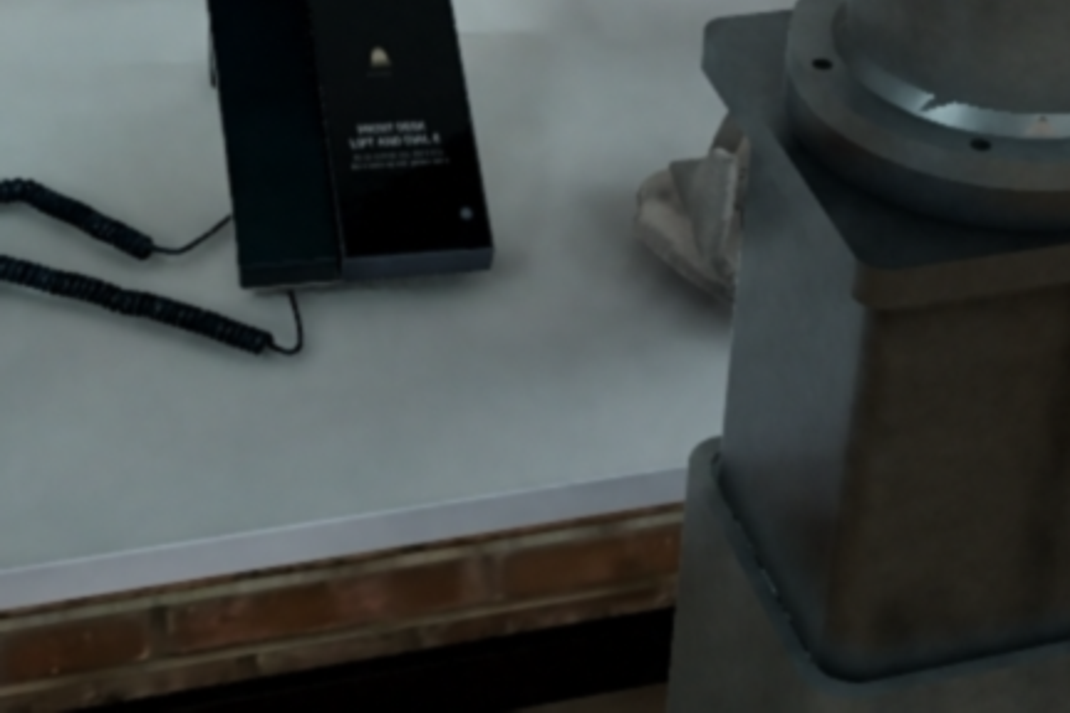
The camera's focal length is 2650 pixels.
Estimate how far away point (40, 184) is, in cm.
129.1
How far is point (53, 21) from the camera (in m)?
1.44
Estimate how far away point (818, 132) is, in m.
0.81
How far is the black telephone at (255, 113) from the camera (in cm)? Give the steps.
Physical size: about 4.6 cm
Opposite edges: (220, 118), (316, 107)
Apparent size = sqrt((316 - 220)^2 + (118 - 107)^2) = 97 px
Distance from the camera = focal length * physical size / apparent size = 2650 * 4.6 / 97 = 125.7 cm
